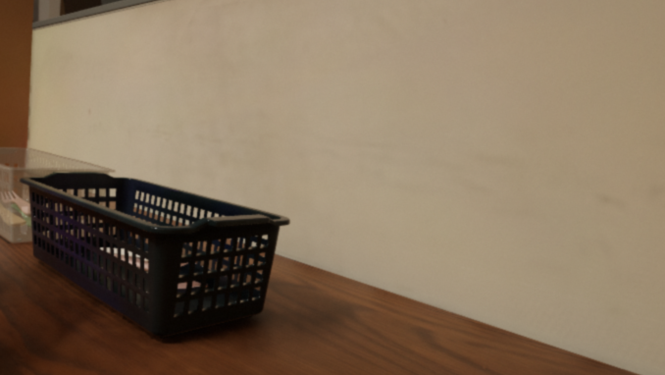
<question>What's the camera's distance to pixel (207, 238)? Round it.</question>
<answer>Approximately 14 in</answer>
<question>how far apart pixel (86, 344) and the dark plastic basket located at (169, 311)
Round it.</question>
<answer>Approximately 2 in</answer>
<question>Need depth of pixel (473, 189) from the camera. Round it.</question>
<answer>Approximately 19 in</answer>
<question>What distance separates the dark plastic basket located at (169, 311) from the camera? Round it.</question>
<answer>Approximately 14 in</answer>
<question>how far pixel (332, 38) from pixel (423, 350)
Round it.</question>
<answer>Approximately 15 in</answer>
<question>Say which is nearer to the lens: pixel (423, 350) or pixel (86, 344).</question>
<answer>Pixel (86, 344)</answer>
